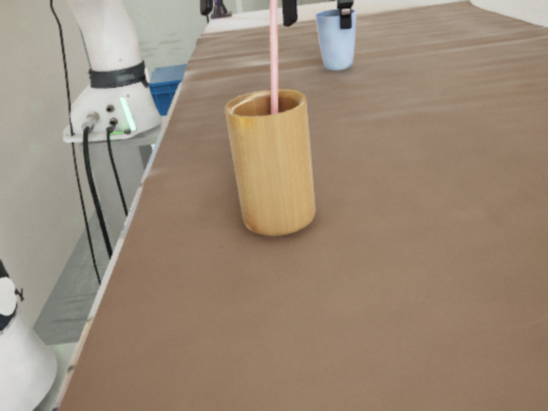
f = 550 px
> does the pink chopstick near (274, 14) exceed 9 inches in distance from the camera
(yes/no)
Yes.
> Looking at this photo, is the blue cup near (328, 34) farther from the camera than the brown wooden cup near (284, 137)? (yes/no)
Yes.
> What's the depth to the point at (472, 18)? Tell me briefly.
Roughly 53.6 inches from the viewpoint.
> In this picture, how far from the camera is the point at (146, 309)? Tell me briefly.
Roughly 18.8 inches from the viewpoint.
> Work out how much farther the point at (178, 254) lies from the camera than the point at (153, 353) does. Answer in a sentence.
It's 4.9 inches farther away.
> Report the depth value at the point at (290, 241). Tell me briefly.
Roughly 21.6 inches.
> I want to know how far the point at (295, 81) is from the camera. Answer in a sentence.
It's roughly 41.3 inches from the lens.
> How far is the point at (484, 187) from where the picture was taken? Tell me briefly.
Estimated at 23.6 inches.
